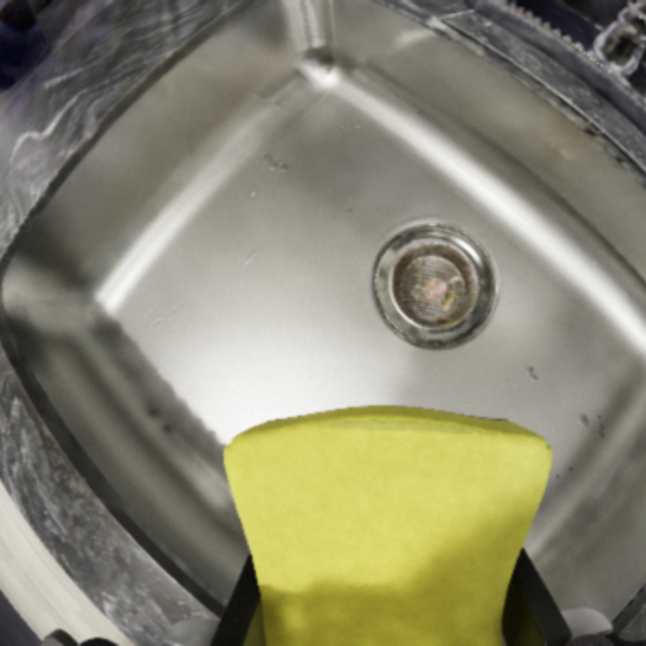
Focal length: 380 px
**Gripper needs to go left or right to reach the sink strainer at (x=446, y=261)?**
right

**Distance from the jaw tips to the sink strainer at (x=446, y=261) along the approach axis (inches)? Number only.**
10.6

